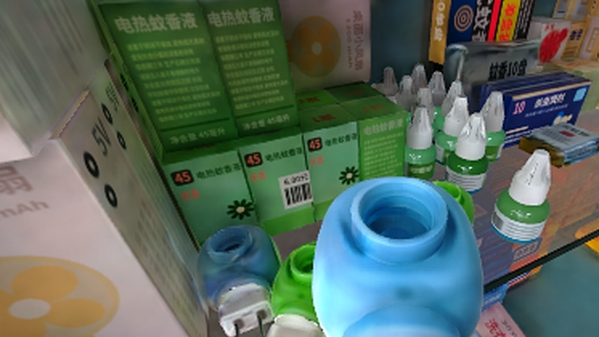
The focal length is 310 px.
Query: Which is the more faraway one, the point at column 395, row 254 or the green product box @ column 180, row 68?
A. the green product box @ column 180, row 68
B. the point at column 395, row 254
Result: A
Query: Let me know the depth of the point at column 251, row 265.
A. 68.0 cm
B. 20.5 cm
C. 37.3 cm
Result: B
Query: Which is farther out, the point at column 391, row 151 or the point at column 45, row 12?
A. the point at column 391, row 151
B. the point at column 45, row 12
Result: A
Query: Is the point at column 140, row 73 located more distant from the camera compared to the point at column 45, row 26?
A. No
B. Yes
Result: B
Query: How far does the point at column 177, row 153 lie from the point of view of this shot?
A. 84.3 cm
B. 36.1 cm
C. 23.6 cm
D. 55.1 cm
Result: C
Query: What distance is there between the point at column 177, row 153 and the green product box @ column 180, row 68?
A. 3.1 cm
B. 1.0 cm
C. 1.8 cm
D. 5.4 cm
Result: D
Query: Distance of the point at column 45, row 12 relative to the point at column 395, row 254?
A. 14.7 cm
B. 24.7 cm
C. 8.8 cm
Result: A
